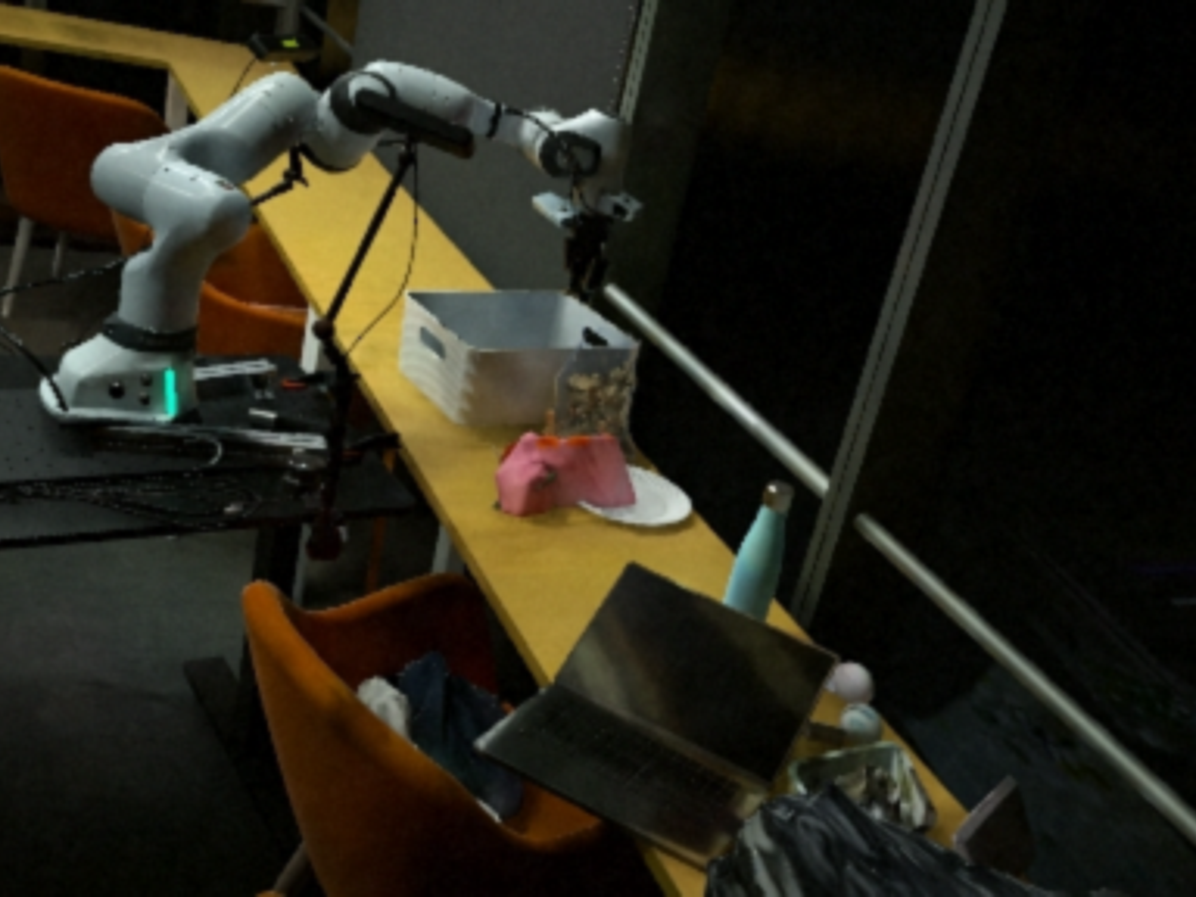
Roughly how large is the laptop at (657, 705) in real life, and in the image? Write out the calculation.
True size ≈ 32.4 cm
Edge pixels: (567, 658), (781, 771)
Apparent size = √((781 - 567)² + (771 - 658)²) = 242 px
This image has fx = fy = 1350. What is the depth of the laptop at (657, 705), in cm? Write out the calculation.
Depth = focal length · true size / apparent size = 1350 · 32.4 / 242 = 180.7 cm
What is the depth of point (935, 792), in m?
1.801
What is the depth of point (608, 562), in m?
2.151
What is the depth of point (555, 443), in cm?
227.0
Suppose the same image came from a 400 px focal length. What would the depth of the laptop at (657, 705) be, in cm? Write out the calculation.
Depth = focal length · true size / apparent size = 400 · 32.4 / 242 = 53.6 cm
